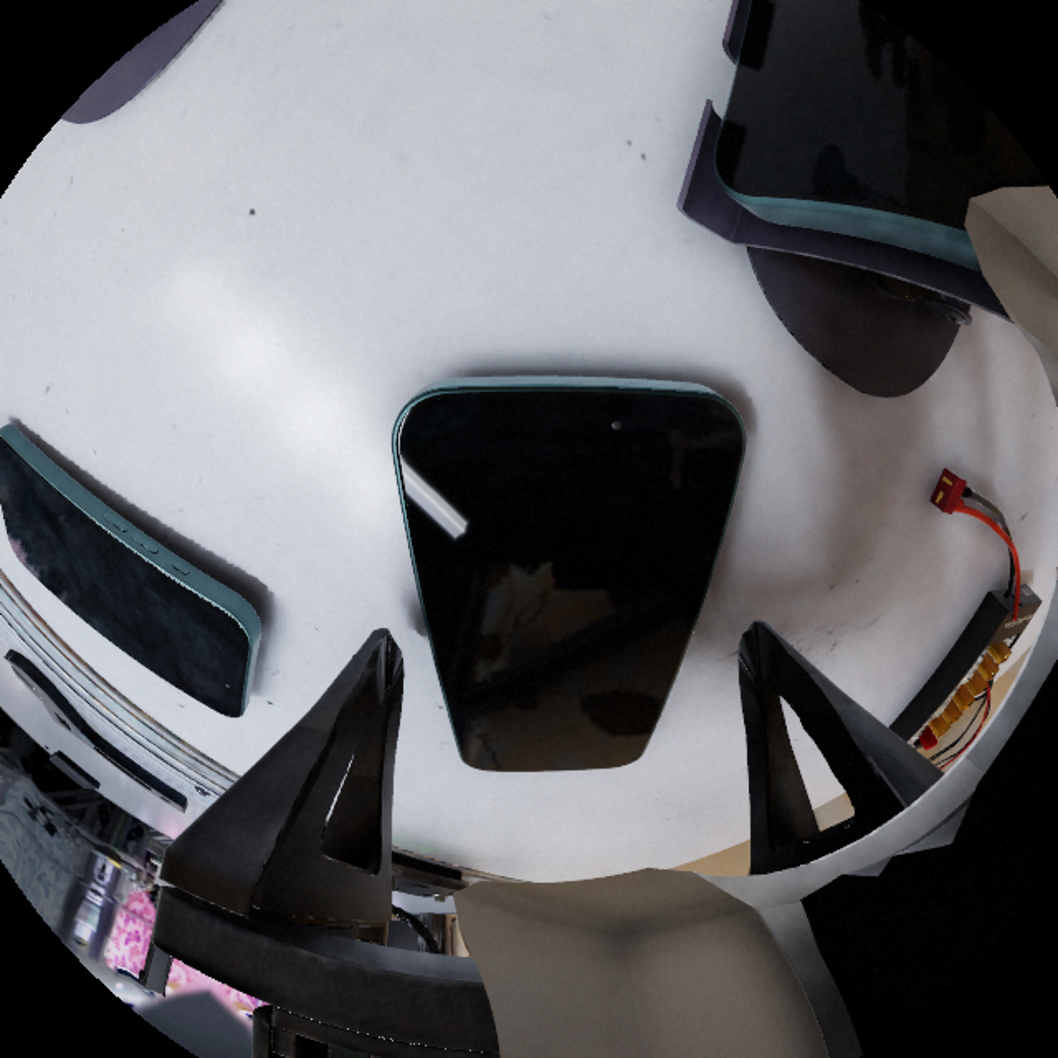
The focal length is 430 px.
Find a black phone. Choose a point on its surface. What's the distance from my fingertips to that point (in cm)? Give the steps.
Where the fingertips would meet: at (581, 645), depth ≈ 10.6 cm
Black phone: at (552, 595), depth ≈ 9.9 cm
Ahead = object depth − fingertip depth = 9.9 − 10.6 = -0.7 cm
Right of the fingertips ≈ -0.8 cm
Down from the fingertips ≈ -1.4 cm
Total distance = √(ahead² + right² + down²) = √((-0.7)² + (-0.8)² + (-1.4)²) = 1.8 cm
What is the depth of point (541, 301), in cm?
7.5
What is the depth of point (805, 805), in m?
0.08
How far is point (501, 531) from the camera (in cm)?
8.9
